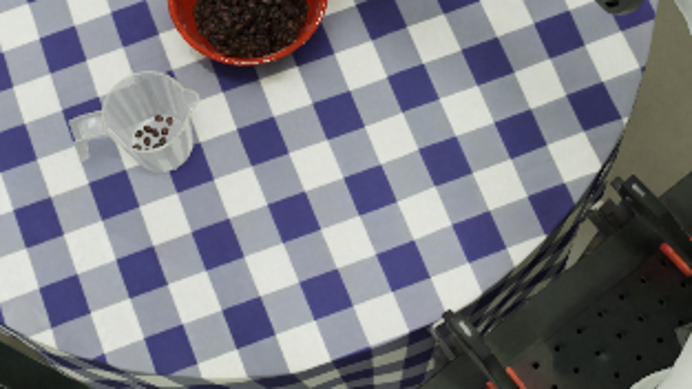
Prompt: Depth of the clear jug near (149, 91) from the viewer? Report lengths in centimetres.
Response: 114.4

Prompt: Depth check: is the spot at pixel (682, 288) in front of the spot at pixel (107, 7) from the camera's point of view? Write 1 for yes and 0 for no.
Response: 1

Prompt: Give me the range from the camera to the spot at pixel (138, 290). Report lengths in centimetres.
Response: 113.0

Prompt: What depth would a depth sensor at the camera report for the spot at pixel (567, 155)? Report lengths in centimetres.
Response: 116.6

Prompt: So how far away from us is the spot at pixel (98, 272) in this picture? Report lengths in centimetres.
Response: 113.7

